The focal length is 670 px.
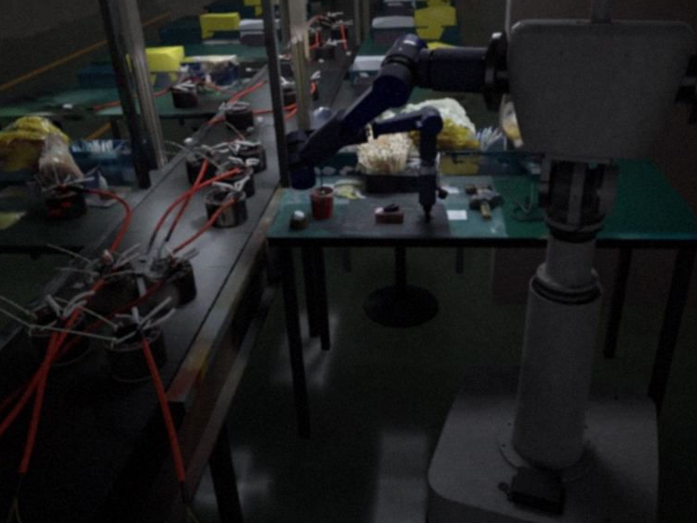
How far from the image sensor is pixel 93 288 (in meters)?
1.456

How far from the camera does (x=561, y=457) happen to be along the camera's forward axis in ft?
5.506

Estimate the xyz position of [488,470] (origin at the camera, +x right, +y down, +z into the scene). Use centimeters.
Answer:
(36.0, 53.9, 171.5)

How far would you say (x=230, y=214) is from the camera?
190.8cm

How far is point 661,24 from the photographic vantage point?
48.07 inches

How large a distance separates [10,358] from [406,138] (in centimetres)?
127.4

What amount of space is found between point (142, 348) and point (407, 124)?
85.6 cm

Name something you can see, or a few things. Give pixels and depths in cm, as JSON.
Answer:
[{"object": "stator", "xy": [135, 343], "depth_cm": 129.4}, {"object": "rectangular bin", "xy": [390, 187], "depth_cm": 207.5}]

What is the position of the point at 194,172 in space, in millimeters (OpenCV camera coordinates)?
(-509, -297, 2206)

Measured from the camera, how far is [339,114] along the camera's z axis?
5.056ft

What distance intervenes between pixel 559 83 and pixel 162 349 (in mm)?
938

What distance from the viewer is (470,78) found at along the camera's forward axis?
1.381 metres

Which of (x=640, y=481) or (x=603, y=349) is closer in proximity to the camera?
(x=640, y=481)

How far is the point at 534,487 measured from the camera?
1609 mm

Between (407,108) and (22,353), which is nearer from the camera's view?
(22,353)

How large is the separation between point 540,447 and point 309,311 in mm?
1286

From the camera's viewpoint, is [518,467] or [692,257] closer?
[518,467]

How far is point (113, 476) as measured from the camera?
3.618 feet
